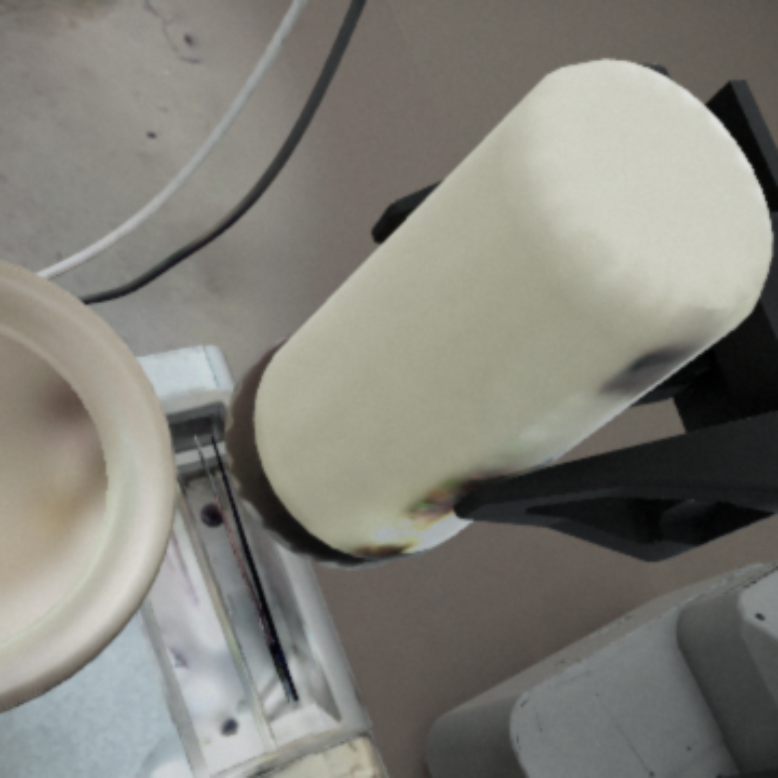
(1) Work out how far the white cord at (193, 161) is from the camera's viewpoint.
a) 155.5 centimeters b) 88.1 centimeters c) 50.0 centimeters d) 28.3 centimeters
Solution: c)
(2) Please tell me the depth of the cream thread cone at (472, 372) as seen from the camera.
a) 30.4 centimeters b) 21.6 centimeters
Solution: b)
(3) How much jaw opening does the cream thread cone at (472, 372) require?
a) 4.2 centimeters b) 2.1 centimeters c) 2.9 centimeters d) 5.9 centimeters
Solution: d)
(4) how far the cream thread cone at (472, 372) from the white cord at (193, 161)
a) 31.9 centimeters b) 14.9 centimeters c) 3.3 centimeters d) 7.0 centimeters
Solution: a)
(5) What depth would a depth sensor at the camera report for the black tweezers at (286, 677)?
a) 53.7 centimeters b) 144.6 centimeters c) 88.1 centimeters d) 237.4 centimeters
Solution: a)
